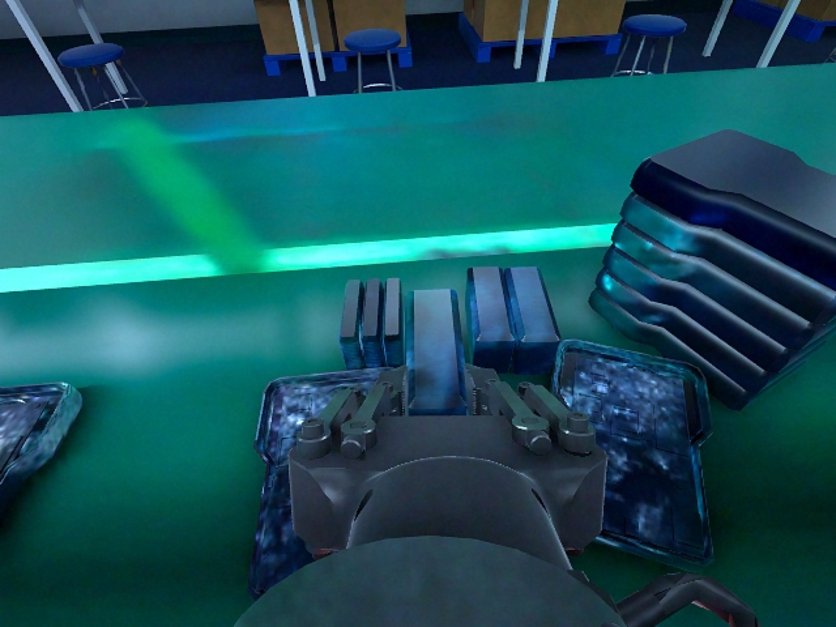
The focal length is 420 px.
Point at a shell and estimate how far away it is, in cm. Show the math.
Position in the image: (792, 289)
Edge pixels: (724, 270), (739, 240)
Apparent span = √((739 - 724)² + (270 - 240)²) = 34 px
Real span ≈ 2.0 cm
Depth = focal length · real span / apparent span = 420 · 2.0 / 34 = 24.7 cm
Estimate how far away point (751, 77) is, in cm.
78.5
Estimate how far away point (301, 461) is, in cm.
11.8
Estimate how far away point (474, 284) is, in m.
0.351
